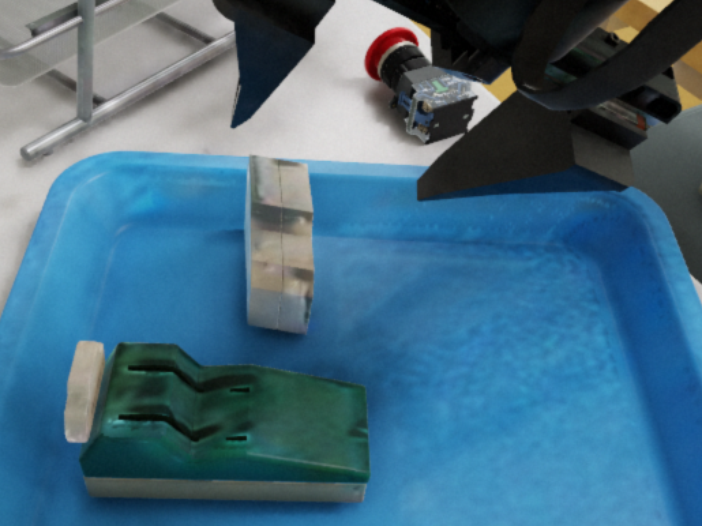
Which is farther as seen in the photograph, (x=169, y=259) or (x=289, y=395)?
(x=169, y=259)

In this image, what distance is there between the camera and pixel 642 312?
1.305ft

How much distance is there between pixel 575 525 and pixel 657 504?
0.122 ft

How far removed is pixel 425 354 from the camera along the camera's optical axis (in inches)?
15.12

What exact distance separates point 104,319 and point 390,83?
0.238 metres

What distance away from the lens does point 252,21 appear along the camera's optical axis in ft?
0.721

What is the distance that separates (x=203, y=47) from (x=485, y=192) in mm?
295

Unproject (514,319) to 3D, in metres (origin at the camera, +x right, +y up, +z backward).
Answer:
(0.080, -0.028, -0.404)

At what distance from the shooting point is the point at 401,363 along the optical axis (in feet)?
1.246

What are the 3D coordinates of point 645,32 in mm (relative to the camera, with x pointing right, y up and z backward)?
(64, 50, -180)

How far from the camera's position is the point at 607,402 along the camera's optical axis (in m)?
0.373

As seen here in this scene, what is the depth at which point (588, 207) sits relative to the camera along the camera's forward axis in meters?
0.439

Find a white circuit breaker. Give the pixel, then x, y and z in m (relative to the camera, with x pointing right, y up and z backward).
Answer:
[277,188], at (-0.034, 0.034, -0.372)

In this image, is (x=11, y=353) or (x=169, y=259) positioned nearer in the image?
(x=11, y=353)

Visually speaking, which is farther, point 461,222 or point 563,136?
point 461,222

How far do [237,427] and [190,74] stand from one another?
298 mm

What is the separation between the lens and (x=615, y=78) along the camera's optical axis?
0.191 meters

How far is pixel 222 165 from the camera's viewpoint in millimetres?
430
